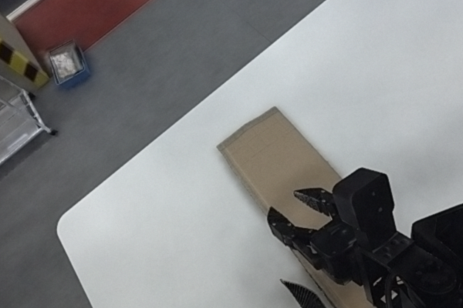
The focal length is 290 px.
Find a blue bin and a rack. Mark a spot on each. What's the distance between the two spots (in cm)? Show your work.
Blue bin: at (71, 65), depth ≈ 189.4 cm
Rack: at (0, 145), depth ≈ 180.3 cm
Gap across the image ≈ 65.5 cm
Depth gap = 189.4 − 180.3 = 9.1 cm
Total distance = √(gap across the image² + depth gap²) = √(65.5² + 9.1²) = 66.1 cm
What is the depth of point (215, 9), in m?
1.911
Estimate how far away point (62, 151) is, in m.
1.789
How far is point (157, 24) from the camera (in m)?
1.984
